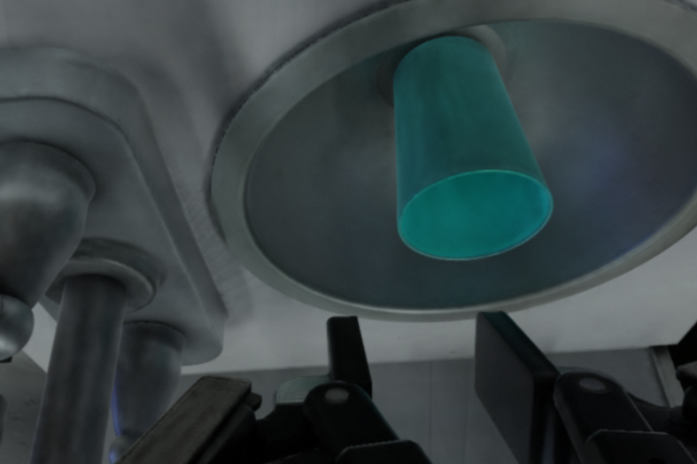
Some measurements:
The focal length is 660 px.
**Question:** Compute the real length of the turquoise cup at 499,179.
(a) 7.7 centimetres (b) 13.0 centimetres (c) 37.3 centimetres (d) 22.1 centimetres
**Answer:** (a) 7.7 centimetres

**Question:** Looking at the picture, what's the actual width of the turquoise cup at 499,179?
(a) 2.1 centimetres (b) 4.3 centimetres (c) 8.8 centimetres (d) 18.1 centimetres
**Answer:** (b) 4.3 centimetres

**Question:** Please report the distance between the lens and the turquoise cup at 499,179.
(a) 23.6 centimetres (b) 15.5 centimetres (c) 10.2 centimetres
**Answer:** (a) 23.6 centimetres

